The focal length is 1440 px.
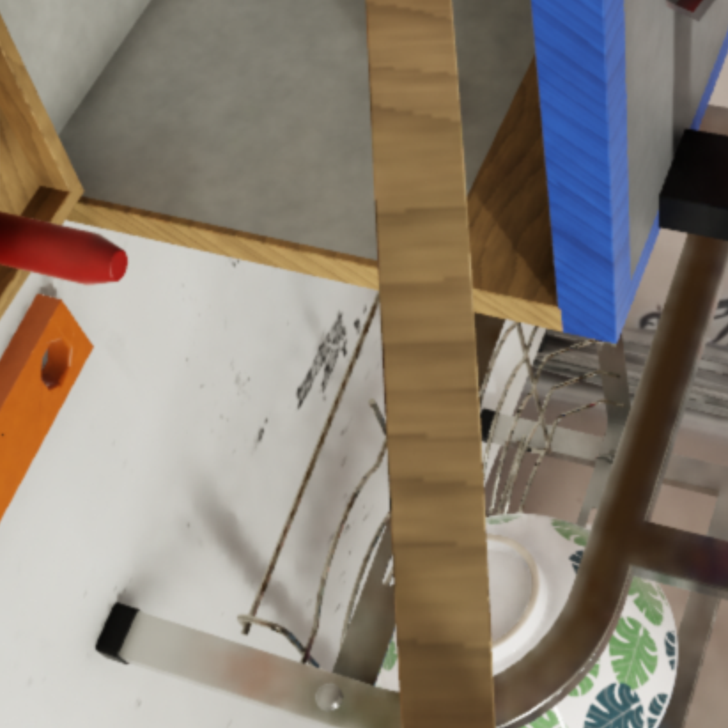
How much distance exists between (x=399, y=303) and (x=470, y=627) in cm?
1.8

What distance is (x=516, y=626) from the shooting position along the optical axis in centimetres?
50.0

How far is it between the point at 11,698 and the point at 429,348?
1.219ft

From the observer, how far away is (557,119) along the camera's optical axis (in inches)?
9.60

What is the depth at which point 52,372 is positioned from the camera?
15.48 inches

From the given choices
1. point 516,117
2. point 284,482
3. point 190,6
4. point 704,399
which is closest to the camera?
point 516,117

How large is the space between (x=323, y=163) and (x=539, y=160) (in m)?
0.05

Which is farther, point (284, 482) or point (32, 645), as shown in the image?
point (284, 482)

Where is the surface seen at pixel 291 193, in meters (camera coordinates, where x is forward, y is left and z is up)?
(0.317, 0.016, 0.037)

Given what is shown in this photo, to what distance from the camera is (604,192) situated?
254 millimetres

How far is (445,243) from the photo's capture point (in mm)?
78

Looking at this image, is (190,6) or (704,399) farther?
(704,399)

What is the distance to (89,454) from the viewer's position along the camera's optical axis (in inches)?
16.89

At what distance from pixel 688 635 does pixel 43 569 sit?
406 millimetres

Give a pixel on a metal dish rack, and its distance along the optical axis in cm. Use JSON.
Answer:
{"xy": [624, 466], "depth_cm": 44.3}

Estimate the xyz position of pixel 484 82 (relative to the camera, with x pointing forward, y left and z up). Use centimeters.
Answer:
(32.8, -2.7, 6.4)

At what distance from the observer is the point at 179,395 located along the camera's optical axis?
47.3 centimetres

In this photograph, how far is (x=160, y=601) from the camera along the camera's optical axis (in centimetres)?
49.3
